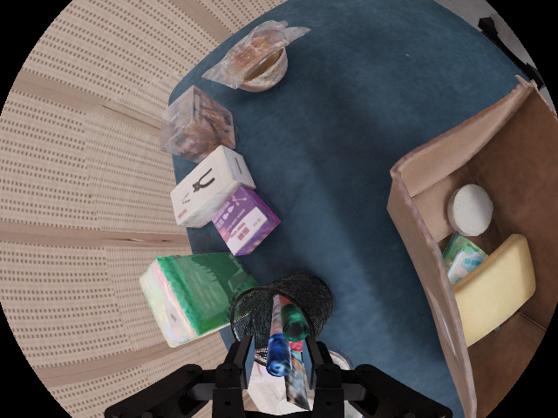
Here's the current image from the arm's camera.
- the clear bag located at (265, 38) lateral side vs the fingertips: left
- the black pen cup located at (315, 289) vert. offset from the tool axis, wrist cam (millimeters; use signs: + is up): 21
- jaw alignment to the clear plastic box located at (187, 132) (millimeters; positive means left and up): 127, 214
- the white box located at (193, 212) offset left or right of the jaws (millimeters; use signs: + is left): 124
